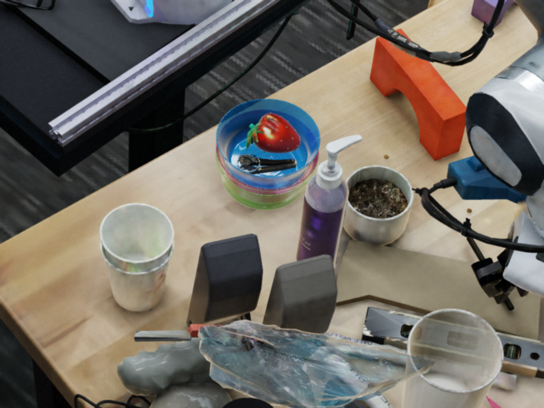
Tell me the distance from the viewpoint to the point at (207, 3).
6.9 feet

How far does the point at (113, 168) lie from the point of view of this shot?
10.4 feet

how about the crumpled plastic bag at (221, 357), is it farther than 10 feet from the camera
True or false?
False

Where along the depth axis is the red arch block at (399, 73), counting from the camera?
6.5 feet

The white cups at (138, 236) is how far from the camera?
6.0 feet

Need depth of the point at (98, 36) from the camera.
6.9 feet

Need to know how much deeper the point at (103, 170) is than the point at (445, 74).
3.6 feet

